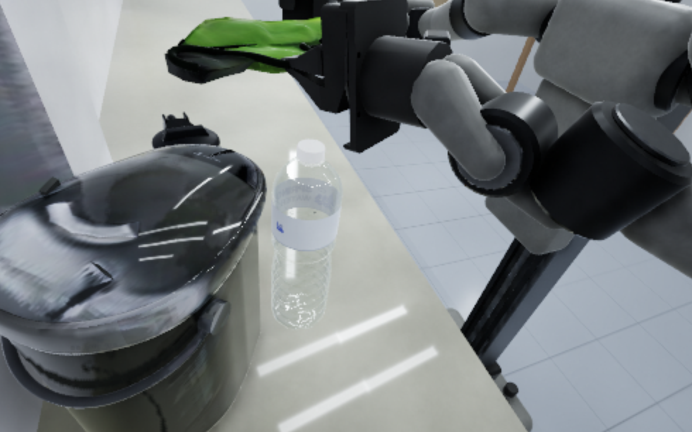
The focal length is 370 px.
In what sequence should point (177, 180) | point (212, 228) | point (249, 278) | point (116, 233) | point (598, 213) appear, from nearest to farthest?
point (598, 213)
point (116, 233)
point (212, 228)
point (177, 180)
point (249, 278)

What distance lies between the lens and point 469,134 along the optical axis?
0.702 ft

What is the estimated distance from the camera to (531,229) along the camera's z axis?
0.659 metres

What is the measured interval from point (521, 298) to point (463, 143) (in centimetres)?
78.4

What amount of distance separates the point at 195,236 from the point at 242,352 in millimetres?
213

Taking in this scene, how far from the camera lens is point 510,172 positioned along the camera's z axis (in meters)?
0.217

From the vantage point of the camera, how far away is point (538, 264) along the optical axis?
794 millimetres

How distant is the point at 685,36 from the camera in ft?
1.332

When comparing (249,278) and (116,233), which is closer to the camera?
(116,233)

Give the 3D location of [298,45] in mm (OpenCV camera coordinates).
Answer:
(-45, -166, 364)

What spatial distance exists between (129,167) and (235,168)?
103 millimetres

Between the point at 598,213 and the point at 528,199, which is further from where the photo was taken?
the point at 528,199

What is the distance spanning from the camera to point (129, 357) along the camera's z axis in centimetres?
30.7

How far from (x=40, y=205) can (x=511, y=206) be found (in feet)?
2.253

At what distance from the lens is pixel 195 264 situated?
1.033 ft

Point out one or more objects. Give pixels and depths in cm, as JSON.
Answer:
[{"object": "clear water bottle", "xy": [298, 230], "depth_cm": 44.9}, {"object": "dark grey kitchen appliance", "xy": [119, 301], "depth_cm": 27.7}]

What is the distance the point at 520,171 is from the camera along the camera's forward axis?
0.215 m

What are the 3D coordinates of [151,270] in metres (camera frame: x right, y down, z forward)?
(-0.150, 0.042, 0.294)
